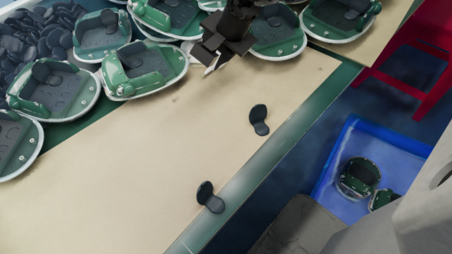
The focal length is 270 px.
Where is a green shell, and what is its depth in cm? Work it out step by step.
Location: (103, 30)
Edges: (73, 44), (131, 27)
Size in the image = √((131 - 73)² + (44 - 27)²) = 60 px
Real size ≈ 14.6 cm
Depth = focal length · real size / size in the image = 270 · 14.6 / 60 = 65.7 cm
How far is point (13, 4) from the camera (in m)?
0.825
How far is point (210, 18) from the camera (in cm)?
52.6
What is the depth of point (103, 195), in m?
0.486
